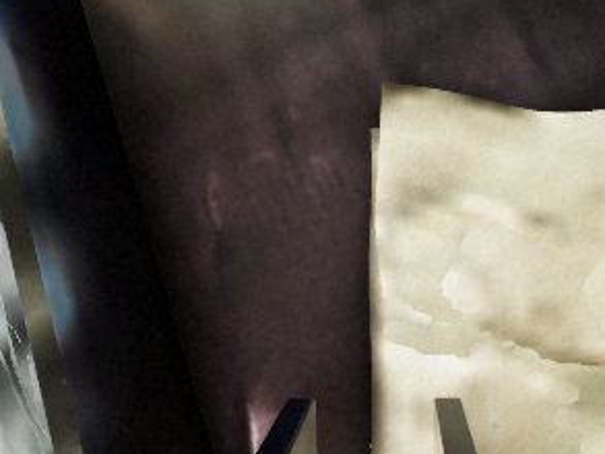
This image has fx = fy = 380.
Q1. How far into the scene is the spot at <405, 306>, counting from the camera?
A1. approx. 122mm

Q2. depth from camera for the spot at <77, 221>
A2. approx. 123mm

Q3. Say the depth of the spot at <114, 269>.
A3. approx. 130mm

